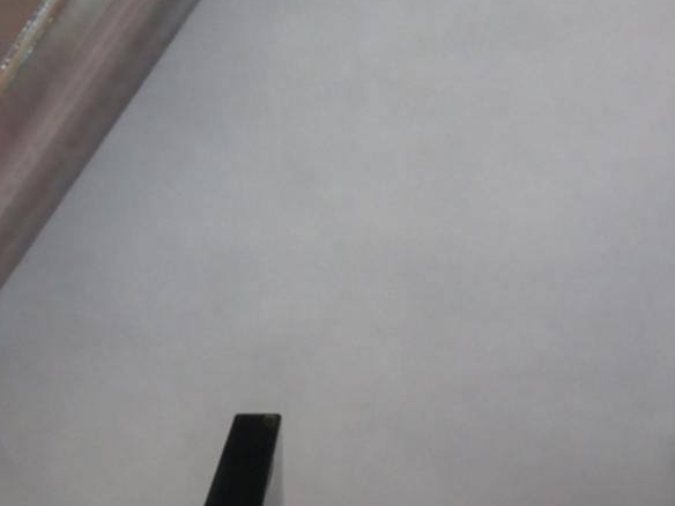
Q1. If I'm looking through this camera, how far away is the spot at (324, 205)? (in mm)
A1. about 278 mm

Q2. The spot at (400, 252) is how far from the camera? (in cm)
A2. about 27.5 cm

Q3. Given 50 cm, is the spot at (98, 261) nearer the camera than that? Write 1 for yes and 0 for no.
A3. 1

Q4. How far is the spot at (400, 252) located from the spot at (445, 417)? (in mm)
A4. about 45 mm

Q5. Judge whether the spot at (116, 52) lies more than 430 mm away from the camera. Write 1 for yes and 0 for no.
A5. 0

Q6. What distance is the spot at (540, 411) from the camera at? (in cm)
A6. about 27.3 cm

